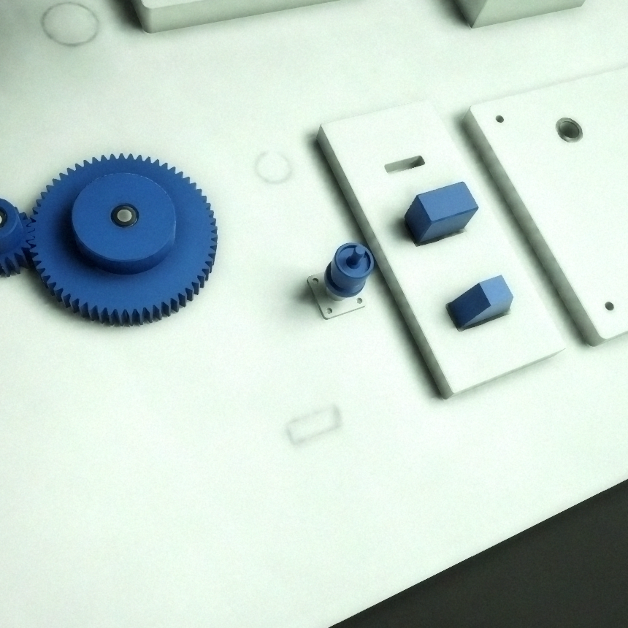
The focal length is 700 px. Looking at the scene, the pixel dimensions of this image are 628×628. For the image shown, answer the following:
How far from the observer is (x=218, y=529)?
0.719 ft

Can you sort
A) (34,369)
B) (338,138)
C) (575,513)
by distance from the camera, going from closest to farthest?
1. (34,369)
2. (575,513)
3. (338,138)

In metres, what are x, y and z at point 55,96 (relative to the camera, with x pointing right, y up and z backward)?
(-0.098, 0.083, -0.267)

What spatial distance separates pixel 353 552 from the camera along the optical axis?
8.83 inches

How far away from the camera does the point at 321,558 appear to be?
22.2cm

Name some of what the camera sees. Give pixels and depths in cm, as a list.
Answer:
- blue stepped cylinder [347,258]: 23.5 cm
- large blue disc [128,288]: 23.3 cm
- blue block [484,298]: 24.1 cm

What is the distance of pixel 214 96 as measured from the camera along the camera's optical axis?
281 millimetres

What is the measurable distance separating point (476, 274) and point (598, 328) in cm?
5.0

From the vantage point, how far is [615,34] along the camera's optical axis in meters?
0.341

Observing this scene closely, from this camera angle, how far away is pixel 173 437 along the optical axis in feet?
0.745

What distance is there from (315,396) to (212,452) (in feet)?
0.130

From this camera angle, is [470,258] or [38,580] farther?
[470,258]

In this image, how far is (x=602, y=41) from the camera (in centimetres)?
33.7

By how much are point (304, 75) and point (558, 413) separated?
17.0 centimetres

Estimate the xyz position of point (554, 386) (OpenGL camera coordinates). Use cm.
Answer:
(8.9, -2.7, -26.1)

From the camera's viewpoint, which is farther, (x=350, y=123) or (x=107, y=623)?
(x=350, y=123)

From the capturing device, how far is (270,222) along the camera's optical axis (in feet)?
0.867

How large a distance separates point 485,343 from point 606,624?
102mm
